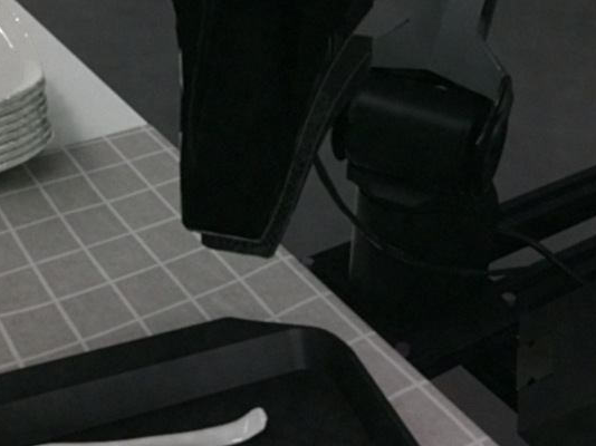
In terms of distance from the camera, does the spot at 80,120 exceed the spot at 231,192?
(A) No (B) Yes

(B) Yes

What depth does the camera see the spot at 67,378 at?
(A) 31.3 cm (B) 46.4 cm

(B) 46.4 cm

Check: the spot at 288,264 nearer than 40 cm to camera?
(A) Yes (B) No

(B) No

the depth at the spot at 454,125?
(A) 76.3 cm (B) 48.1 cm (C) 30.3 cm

(B) 48.1 cm

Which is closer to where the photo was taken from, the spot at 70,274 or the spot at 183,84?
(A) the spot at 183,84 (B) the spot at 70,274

(A) the spot at 183,84

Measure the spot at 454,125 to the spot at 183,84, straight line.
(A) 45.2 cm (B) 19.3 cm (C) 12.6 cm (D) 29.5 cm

(D) 29.5 cm

